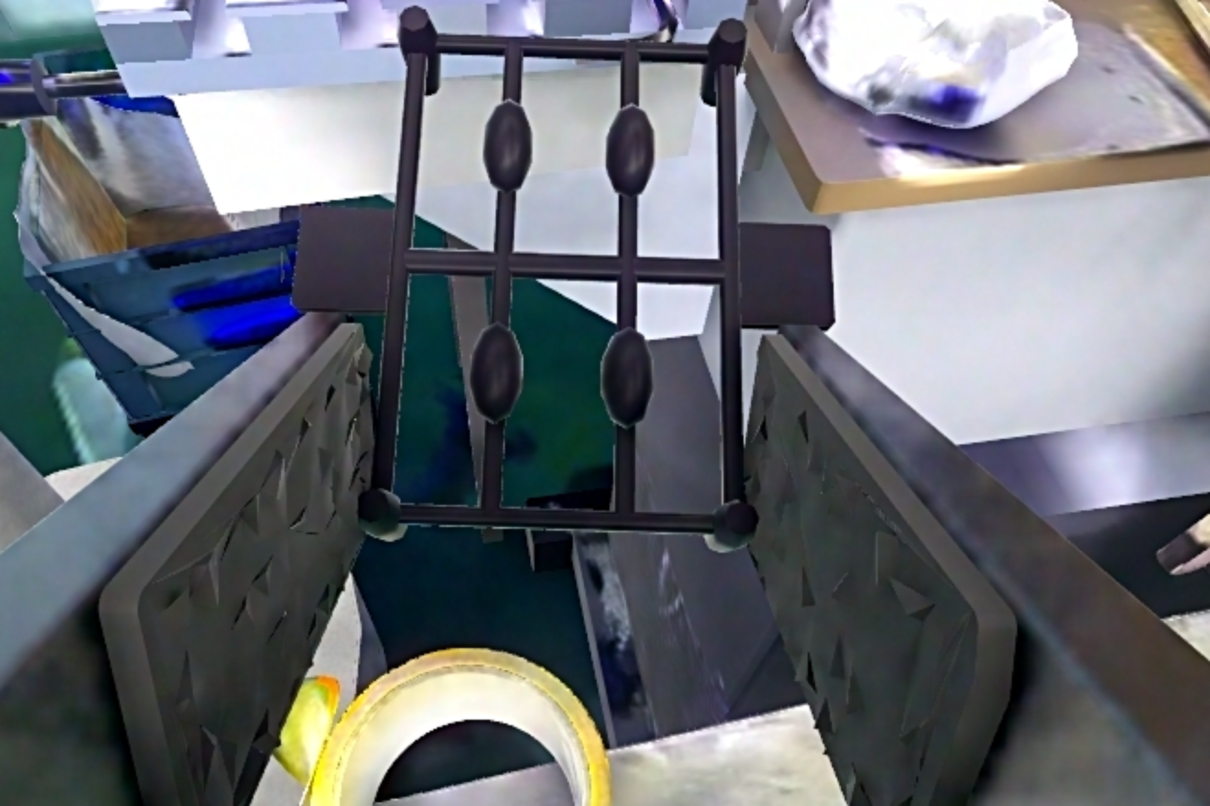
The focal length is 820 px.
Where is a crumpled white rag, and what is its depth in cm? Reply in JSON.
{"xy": [997, 57], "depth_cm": 25.3}
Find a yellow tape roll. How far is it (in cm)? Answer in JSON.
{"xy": [535, 702], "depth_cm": 27.8}
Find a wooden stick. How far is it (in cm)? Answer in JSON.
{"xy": [1205, 32], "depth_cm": 30.3}
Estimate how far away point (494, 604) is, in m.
1.146
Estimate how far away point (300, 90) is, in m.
0.201
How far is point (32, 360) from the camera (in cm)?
136.3
